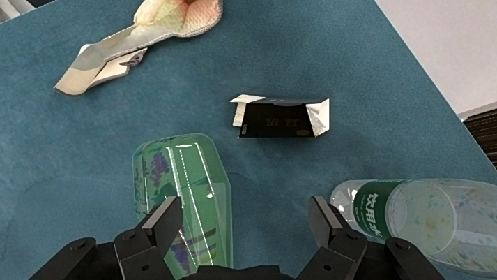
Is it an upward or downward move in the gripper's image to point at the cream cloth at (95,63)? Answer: up
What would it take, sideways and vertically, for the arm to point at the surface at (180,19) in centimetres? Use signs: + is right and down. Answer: [-9.7, -17.5]
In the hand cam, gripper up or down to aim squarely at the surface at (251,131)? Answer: up
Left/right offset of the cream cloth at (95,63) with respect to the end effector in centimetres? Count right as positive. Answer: -20.6
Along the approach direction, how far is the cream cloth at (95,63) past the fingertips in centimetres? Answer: 16.7
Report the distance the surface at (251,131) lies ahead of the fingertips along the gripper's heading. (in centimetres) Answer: 12.5
